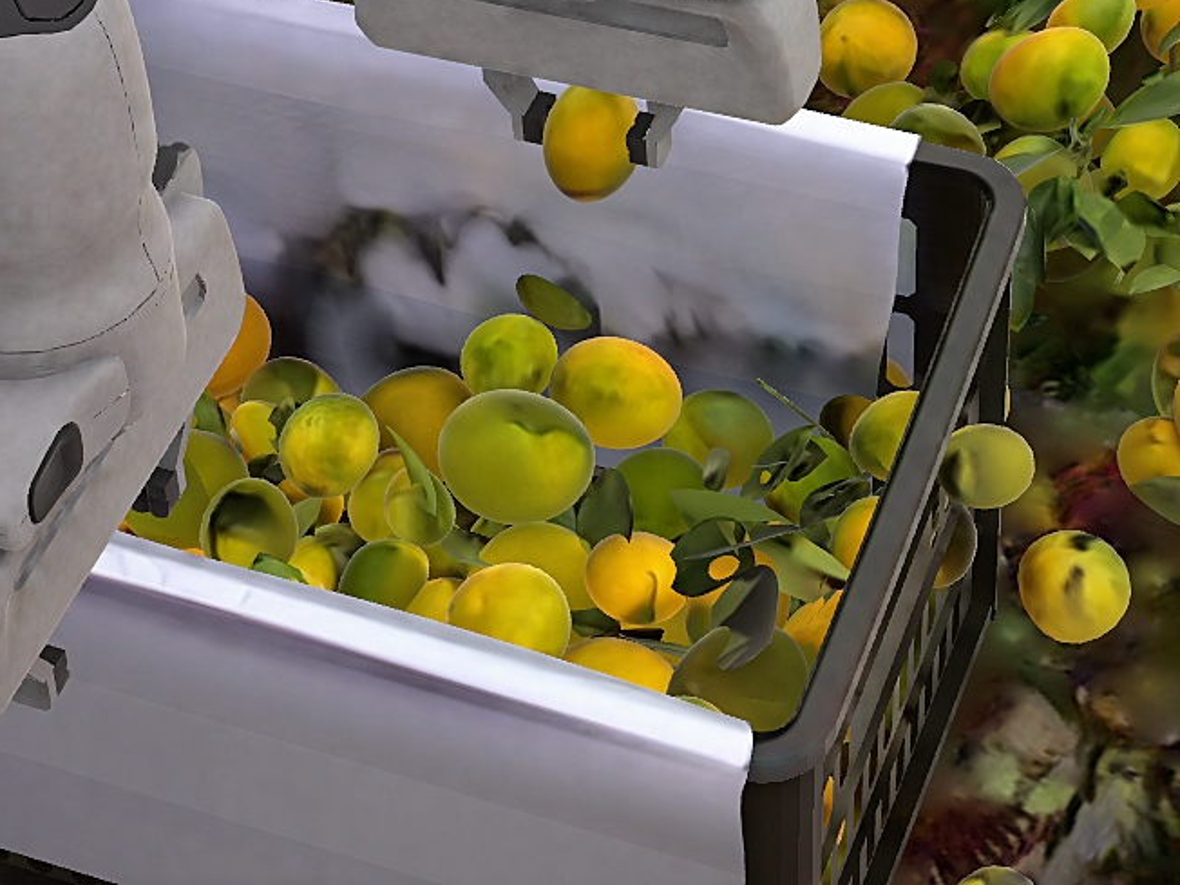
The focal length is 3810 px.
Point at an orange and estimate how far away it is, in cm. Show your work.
Pixel: (594, 154)
Opposite edges: (543, 142), (625, 145)
Size in the image = √((625 - 543)² + (145 - 142)²) = 82 px
Actual size ≈ 3.6 cm
Distance from the camera = focal length × actual size / size in the image = 3810 × 3.6 / 82 = 167.3 cm
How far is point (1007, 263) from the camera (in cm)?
168.9
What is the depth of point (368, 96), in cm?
182.0
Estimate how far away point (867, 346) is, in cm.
182.7
